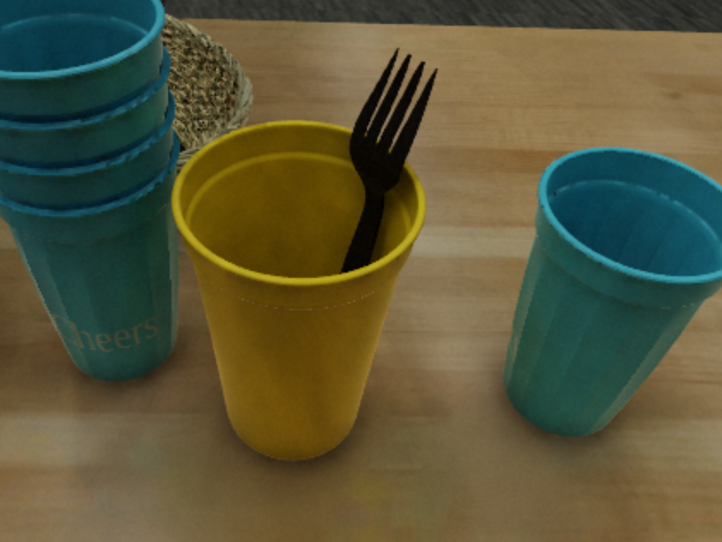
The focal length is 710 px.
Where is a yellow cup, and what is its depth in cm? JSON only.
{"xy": [266, 287], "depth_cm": 21.7}
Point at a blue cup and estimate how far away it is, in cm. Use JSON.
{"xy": [577, 323], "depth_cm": 26.8}
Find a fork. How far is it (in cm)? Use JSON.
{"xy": [373, 156], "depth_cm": 25.2}
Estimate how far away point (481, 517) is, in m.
0.294
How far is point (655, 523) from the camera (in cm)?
29.5
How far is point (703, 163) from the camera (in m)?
0.478
